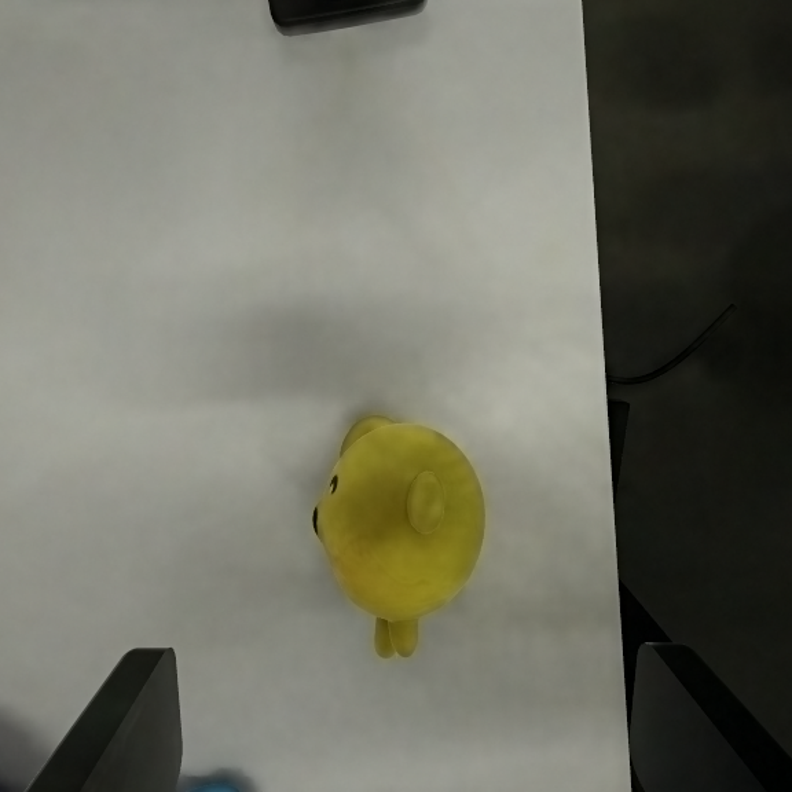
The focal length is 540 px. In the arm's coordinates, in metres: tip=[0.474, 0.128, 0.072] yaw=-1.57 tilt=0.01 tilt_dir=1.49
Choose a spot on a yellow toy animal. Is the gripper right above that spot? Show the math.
Yellow toy animal: pixel (398, 538)
Going straight down, the gripper lands at: (400, 582)
Offset right in the picture ≈ -0.001 m
Offset up in the picture ≈ 0.010 m
Picture right, in the arm's axes = (cos(yaw), sin(yaw)) = (cos(-1.57), sin(-1.57)) = (0.001, -1.000)
Picture up, in the arm's axes = (-sin(yaw), cos(yaw)) = (1.000, 0.001)
Move = offset right * picture right + offset up * picture up = -0.001 * (0.001, -1.000) + 0.010 * (1.000, 0.001) = (0.010, 0.001) m
Goal = tip + move = (0.474, 0.128) + (0.010, 0.001) = (0.484, 0.129) m
Distance to move = sqrt(0.010^2 + 0.001^2) = 0.010 m
Lined up (within 0.02 m)? 0.010 < 0.02, so yes
